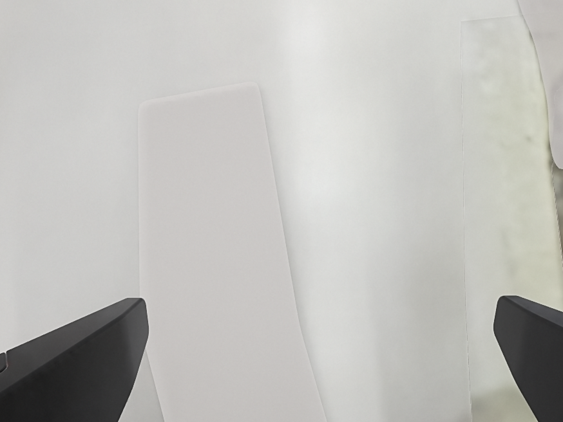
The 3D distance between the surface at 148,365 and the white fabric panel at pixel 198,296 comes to 3.9 cm.
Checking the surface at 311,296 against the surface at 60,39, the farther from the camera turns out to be the surface at 60,39.
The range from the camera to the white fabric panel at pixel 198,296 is 21.4 cm.
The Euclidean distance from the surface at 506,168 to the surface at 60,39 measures 24.9 cm.
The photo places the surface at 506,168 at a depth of 23.4 cm.
